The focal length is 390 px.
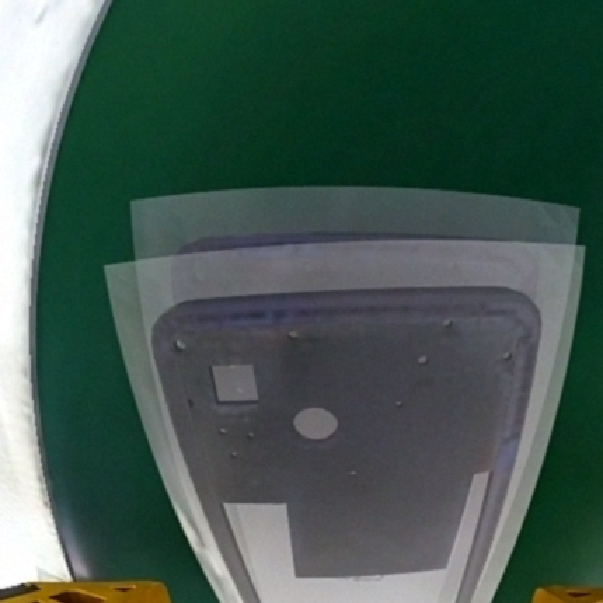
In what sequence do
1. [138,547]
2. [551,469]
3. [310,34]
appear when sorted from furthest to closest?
[138,547], [551,469], [310,34]

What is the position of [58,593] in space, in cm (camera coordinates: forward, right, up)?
(5.7, -5.7, -6.0)

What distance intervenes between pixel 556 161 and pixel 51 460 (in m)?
0.166

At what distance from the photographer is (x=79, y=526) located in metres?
0.115

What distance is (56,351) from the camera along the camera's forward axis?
9.3 centimetres

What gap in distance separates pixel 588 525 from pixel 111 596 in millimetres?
154

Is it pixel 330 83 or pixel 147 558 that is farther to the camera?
pixel 147 558

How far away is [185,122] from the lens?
0.074 metres

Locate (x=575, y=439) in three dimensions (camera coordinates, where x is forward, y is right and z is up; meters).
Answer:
(0.087, 0.078, -0.038)

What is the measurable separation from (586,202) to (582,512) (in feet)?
0.346

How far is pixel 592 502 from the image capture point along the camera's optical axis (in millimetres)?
94

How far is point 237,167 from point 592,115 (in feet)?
0.259

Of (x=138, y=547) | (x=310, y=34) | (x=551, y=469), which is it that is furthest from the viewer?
(x=138, y=547)

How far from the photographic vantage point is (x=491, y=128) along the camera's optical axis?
6.8 cm

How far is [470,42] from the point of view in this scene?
6.4 cm

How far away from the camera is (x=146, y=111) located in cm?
7.4

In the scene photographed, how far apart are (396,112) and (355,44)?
1.7 centimetres

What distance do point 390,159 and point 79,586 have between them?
0.117 m

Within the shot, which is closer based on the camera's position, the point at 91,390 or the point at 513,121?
the point at 513,121

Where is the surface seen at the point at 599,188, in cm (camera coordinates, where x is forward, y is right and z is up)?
(6.8, 6.6, 2.9)

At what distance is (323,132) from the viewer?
7.3cm

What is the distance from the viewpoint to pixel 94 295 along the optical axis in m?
0.087

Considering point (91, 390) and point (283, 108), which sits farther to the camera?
point (91, 390)
